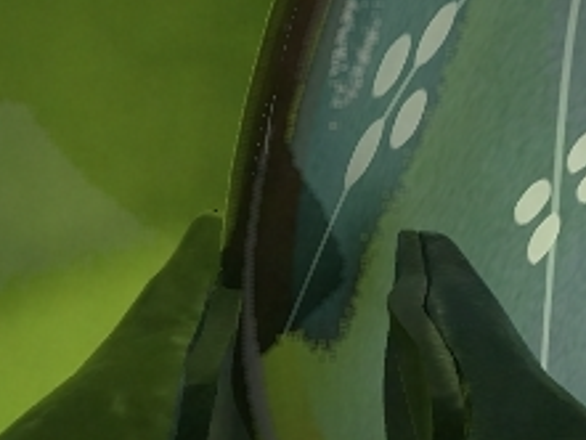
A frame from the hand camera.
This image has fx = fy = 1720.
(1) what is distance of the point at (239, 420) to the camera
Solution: Around 14.4 cm.
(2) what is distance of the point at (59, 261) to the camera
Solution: Around 16.7 cm.
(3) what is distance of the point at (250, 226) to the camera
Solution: Around 12.4 cm.
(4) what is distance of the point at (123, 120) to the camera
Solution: Around 15.7 cm.
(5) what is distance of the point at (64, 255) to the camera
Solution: Around 16.7 cm.
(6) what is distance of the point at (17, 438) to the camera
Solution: Around 10.0 cm.
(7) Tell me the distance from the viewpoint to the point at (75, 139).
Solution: Looks like 15.6 cm.
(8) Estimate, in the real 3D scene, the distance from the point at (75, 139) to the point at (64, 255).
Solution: 1.5 cm or so.
